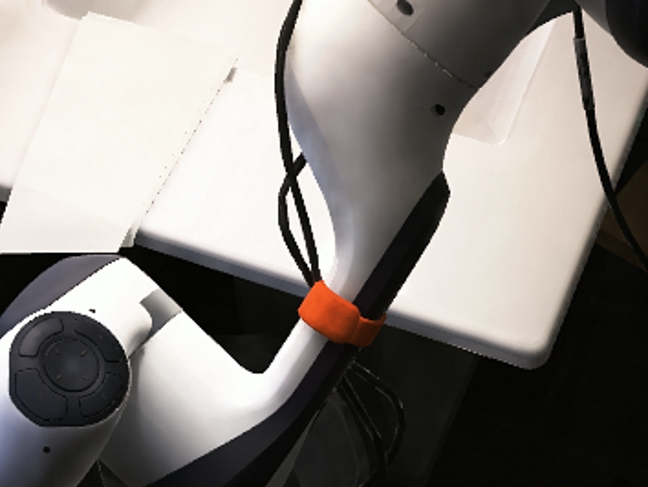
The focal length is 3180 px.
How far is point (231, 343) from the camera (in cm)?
282.2
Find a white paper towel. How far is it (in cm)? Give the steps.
Position in the image: (134, 90)
Endpoints: (40, 122), (170, 175)
Size in the image = sqrt((170 - 40)^2 + (175 - 122)^2) = 140 px
Physical size ≈ 10.2 cm
Distance from the camera = focal length * physical size / size in the image = 3180 * 10.2 / 140 = 231.7 cm
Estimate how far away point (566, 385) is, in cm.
309.7
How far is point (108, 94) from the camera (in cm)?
224.2
